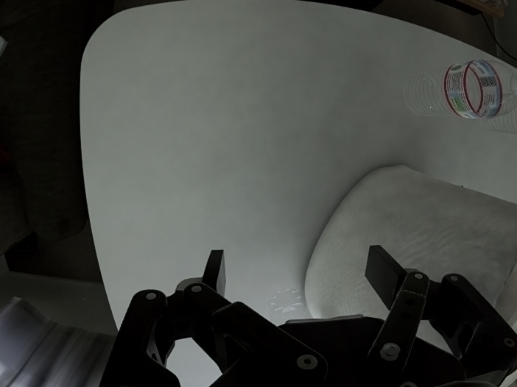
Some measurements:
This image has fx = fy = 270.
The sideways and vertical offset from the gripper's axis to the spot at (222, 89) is 6.1 cm to the left and 12.5 cm up.
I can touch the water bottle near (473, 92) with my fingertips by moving 18.7 cm to the right, 12.8 cm up and 5.8 cm forward.
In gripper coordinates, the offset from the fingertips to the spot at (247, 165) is 3.0 cm to the left, 2.7 cm up and 20.1 cm forward.
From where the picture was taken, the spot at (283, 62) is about 31.0 cm away.
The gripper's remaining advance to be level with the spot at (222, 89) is 20.1 cm.
